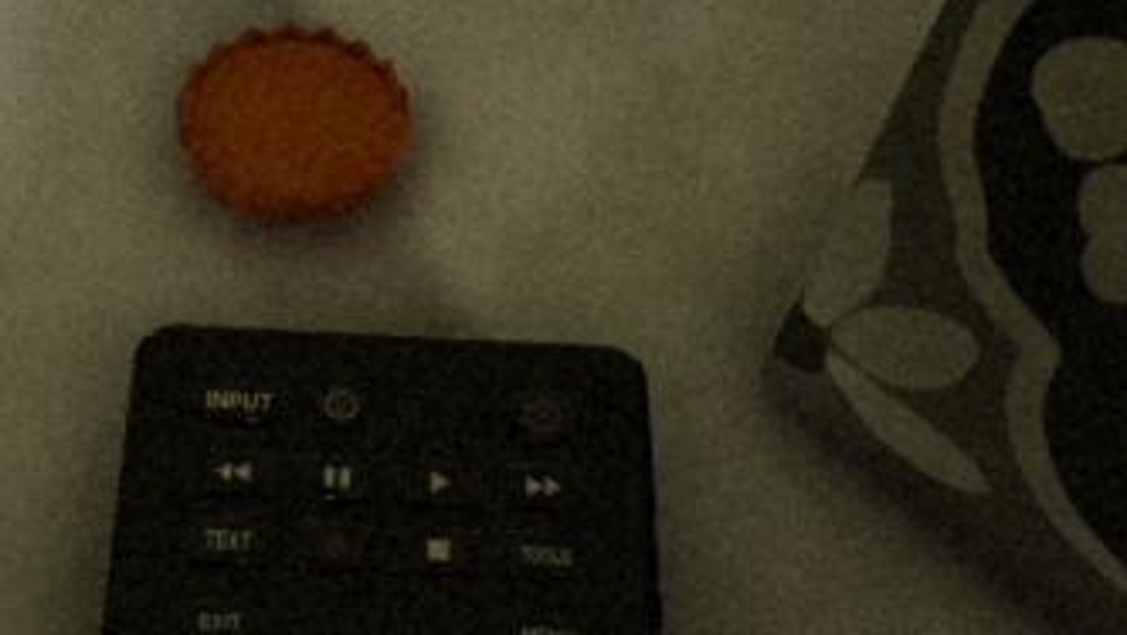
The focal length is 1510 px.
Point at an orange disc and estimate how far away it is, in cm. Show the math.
Position in the image: (269, 123)
Endpoints: (177, 104), (406, 143)
Apparent size = √((406 - 177)² + (143 - 104)²) = 232 px
Actual size ≈ 3.2 cm
Depth = focal length · actual size / apparent size = 1510 · 3.2 / 232 = 20.8 cm
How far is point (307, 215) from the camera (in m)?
0.201
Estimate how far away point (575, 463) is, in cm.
15.5
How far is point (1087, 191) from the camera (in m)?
0.139
